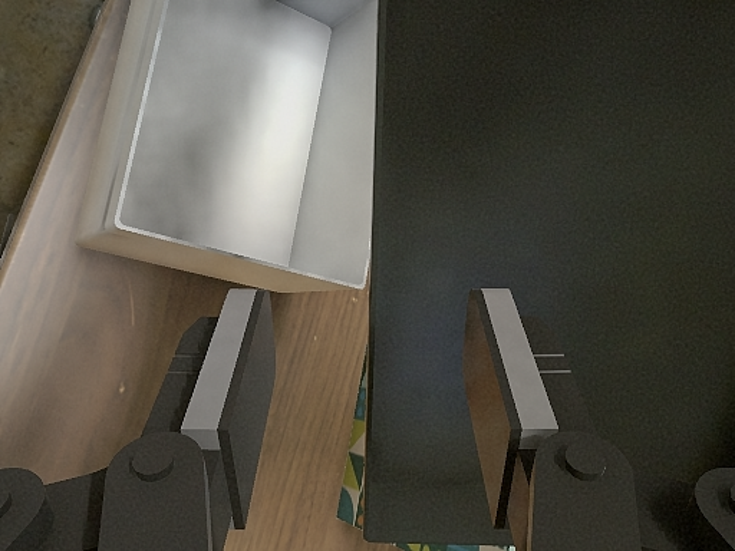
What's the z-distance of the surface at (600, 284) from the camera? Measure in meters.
0.160

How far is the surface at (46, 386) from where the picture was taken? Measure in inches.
11.4

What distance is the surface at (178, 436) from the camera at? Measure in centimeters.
8.7

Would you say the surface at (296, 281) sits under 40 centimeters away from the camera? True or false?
True.

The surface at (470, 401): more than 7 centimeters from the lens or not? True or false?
True.

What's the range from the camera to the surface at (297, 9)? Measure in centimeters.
36.5

